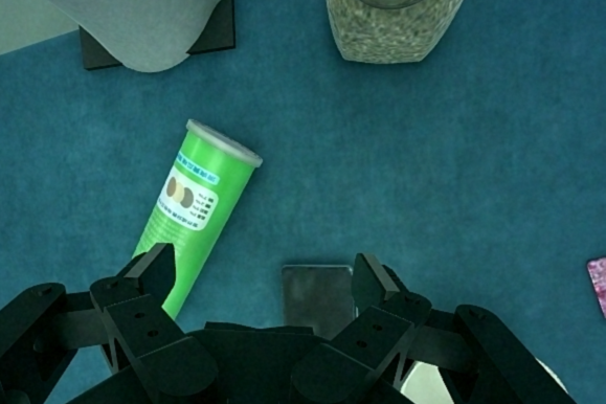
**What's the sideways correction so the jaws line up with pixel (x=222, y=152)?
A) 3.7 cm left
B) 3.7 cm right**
A

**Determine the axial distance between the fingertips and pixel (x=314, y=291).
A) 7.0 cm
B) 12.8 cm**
B

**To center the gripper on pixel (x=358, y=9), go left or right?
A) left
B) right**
B

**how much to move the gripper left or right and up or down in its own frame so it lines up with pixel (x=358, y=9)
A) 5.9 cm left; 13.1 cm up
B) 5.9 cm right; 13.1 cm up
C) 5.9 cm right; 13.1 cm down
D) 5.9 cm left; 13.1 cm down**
B

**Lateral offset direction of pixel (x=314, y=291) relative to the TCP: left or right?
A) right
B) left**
A

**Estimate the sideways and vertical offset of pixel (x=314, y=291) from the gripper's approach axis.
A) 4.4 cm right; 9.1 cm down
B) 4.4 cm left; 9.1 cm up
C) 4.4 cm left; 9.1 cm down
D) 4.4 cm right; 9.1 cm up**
A

